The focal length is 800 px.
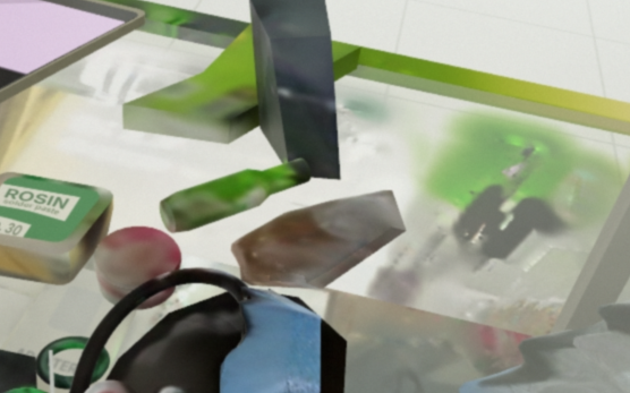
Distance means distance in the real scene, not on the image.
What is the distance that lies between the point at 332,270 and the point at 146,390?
4.94 inches

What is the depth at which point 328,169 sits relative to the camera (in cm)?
51.7

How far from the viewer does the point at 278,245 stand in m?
0.434

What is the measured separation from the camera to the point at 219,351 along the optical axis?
1.311 feet

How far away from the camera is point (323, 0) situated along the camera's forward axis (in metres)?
0.496

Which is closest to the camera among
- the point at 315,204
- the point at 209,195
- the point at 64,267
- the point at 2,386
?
the point at 2,386

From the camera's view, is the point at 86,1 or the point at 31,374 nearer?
the point at 31,374

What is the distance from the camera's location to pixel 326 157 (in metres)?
0.510

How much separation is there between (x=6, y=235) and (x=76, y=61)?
21.6cm

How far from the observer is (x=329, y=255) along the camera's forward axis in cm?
44.9

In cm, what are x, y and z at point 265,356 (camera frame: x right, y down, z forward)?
(-2.1, 6.9, 34.7)

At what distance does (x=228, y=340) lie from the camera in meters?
0.406

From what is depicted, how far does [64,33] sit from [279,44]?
0.735 feet

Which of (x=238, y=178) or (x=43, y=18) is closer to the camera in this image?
(x=238, y=178)

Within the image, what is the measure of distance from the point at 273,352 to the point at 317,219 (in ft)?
0.426

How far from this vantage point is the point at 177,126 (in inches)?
20.83

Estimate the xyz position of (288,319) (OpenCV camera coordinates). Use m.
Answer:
(-0.012, 0.057, 0.371)
